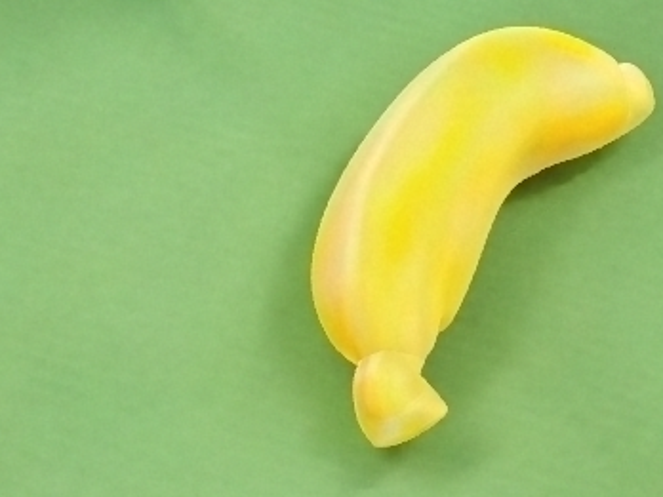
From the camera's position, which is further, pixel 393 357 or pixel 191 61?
pixel 191 61

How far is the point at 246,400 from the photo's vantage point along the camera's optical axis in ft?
1.993

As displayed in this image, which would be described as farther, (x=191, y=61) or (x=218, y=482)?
(x=191, y=61)

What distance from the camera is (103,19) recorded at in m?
0.645

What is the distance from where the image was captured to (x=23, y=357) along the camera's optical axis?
24.04 inches

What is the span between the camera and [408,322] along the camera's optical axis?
0.596 m

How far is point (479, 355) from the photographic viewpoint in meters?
0.613

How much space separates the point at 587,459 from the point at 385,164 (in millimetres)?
44

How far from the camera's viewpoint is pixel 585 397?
1.998ft

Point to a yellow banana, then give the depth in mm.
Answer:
[381,273], 596 mm

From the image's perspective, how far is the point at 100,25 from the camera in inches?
25.35

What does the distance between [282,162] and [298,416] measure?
40mm

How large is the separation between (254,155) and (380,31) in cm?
2.7

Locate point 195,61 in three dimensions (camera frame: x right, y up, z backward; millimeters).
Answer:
(-18, 24, -640)

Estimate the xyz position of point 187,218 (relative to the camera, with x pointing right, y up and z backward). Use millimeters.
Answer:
(-18, 4, -625)

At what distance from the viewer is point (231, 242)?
2.042 feet

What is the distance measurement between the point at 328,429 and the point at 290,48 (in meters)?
0.061
